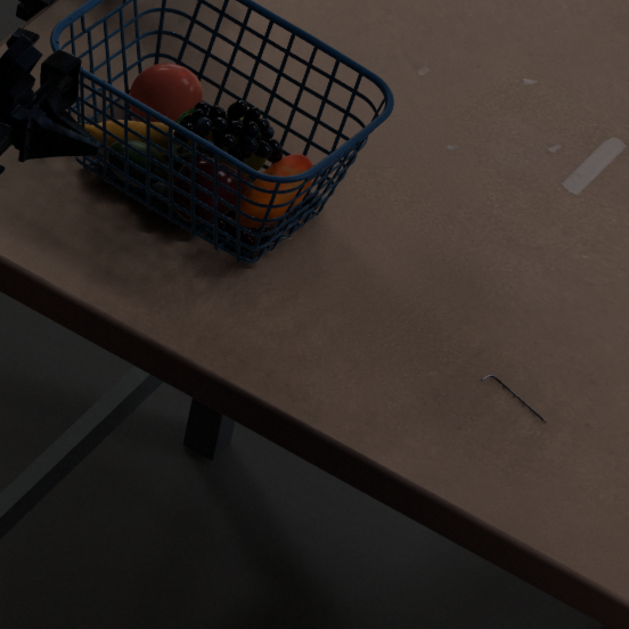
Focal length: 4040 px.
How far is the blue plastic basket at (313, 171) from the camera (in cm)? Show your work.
Physical span ≈ 34.9 cm
Edge pixels: (61, 19), (335, 186)
Span in pixels = sqrt((335 - 61)^2 + (186 - 19)^2) = 321 px
Depth = focal length * physical span / span in pixels = 4040 * 34.9 / 321 = 439.2 cm
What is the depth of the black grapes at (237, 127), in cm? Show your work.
Physical span ≈ 10.9 cm
Edge pixels: (197, 103), (282, 154)
Span in pixels = sqrt((282 - 197)^2 + (154 - 103)^2) = 99 px
Depth = focal length * physical span / span in pixels = 4040 * 10.9 / 99 = 444.8 cm
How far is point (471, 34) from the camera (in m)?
4.82
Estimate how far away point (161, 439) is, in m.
5.55
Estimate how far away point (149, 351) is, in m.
4.30
